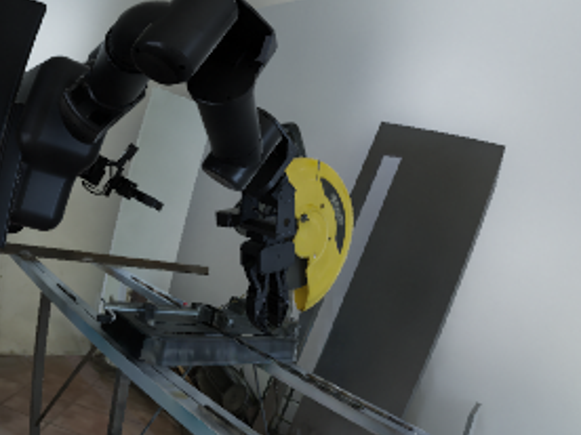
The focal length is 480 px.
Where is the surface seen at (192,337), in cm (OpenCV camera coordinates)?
(-18.6, 22.2, 86.7)

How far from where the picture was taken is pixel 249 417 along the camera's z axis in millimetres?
2522

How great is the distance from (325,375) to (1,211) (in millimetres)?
1634

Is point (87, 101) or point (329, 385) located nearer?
point (87, 101)

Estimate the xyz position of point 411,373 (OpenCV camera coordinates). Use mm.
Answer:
(490, 623, 1813)

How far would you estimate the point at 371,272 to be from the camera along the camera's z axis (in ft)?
6.977

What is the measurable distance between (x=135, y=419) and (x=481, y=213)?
2075 millimetres

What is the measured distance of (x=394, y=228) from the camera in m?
2.143

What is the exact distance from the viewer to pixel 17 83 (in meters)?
0.771

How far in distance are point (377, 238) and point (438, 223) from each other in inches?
11.91

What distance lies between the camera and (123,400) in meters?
1.541

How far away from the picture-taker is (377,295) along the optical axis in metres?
2.058

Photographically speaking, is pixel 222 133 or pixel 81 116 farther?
pixel 81 116

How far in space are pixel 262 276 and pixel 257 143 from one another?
25.0 centimetres

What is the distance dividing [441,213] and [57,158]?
1.627m

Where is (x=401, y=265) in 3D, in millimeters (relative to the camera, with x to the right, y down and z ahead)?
(483, 207, 2045)

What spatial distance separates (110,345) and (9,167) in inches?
15.60

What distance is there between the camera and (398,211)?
2.165m

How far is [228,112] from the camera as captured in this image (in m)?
0.571

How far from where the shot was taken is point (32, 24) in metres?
0.763

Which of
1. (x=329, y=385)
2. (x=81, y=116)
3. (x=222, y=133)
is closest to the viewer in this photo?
(x=222, y=133)

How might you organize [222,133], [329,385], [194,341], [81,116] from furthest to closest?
[329,385] > [194,341] > [81,116] > [222,133]
